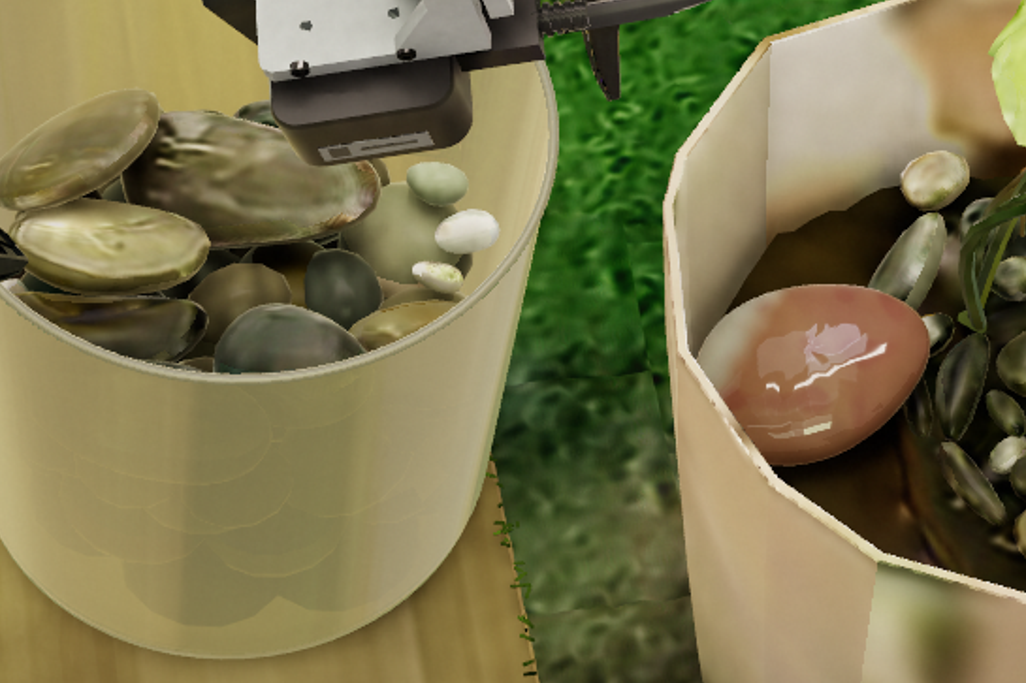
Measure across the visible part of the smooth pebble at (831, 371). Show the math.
True size ≈ 4.9 cm
Edges: (775, 291), (874, 432)
Size in pixels = √((874 - 775)² + (432 - 291)²) = 172 px
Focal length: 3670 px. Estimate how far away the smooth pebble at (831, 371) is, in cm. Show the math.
Depth = focal length × true size / size in pixels = 3670 × 4.9 / 172 = 104.6 cm
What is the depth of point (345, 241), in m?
1.076
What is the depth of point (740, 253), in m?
1.035
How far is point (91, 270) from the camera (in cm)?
100.7
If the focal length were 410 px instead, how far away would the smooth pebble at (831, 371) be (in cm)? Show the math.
Depth = focal length × true size / size in pixels = 410 × 4.9 / 172 = 11.7 cm
